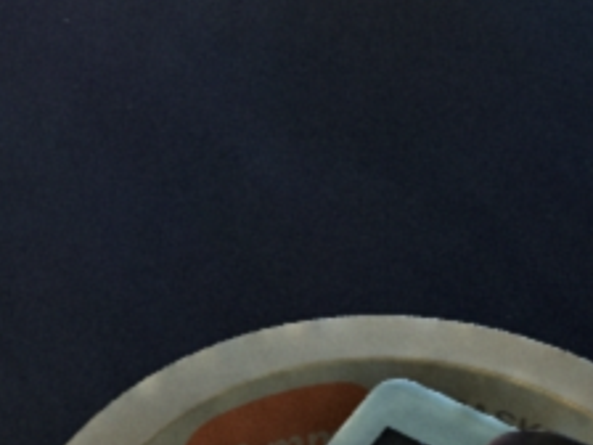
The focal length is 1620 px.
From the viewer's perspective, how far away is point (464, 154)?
29.3 centimetres

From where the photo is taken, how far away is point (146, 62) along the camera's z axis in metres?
0.313

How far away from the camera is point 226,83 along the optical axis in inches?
12.12

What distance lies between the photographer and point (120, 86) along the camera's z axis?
30.7cm

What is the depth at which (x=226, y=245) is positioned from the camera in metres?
0.275

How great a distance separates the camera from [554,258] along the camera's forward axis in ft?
0.896

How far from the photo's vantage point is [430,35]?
0.319 meters

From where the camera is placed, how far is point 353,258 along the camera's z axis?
0.894 ft

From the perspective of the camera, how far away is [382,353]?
8.39 inches
